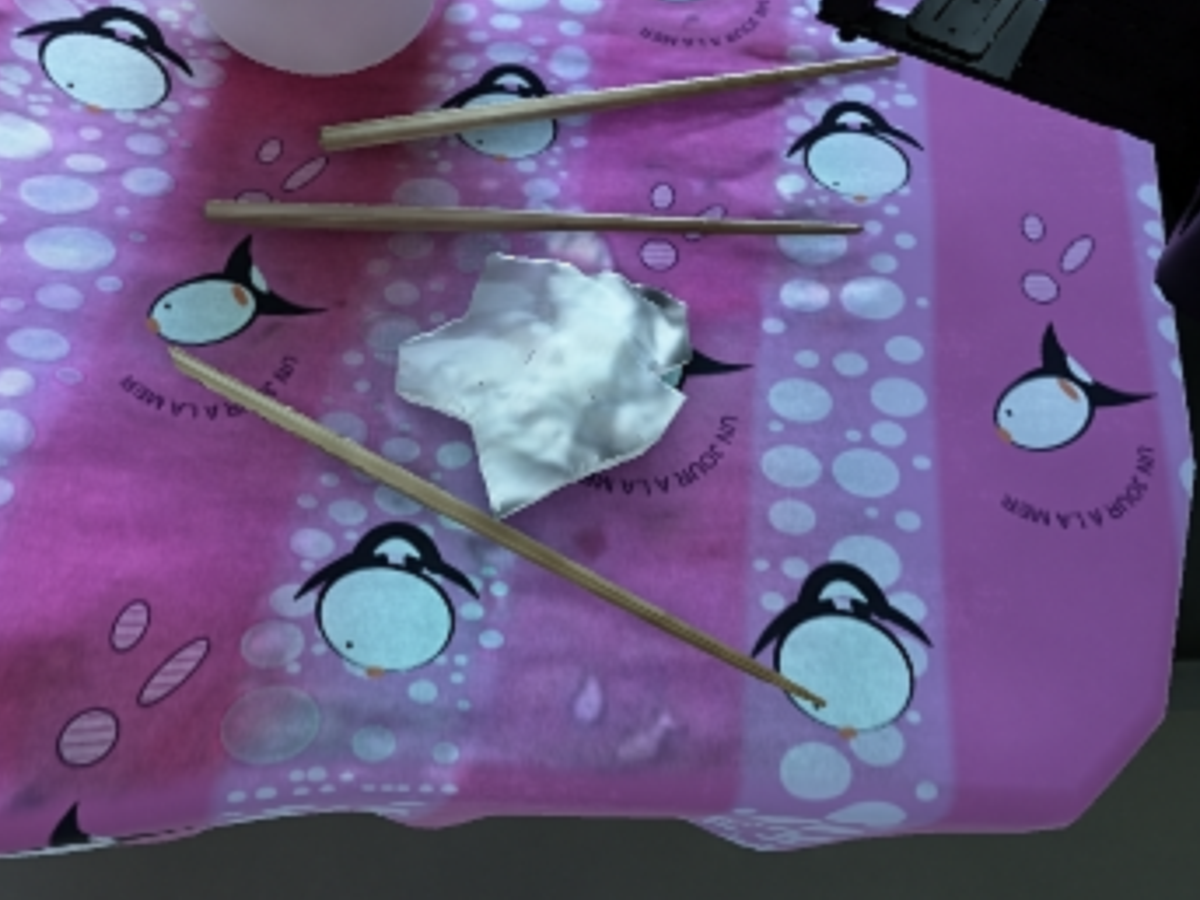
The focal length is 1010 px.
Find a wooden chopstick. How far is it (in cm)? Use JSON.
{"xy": [432, 499], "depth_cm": 31.4}
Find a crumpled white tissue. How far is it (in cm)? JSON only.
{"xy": [596, 390], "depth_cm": 32.2}
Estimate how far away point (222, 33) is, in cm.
38.8
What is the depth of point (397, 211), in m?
0.362
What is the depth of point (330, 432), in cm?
32.1
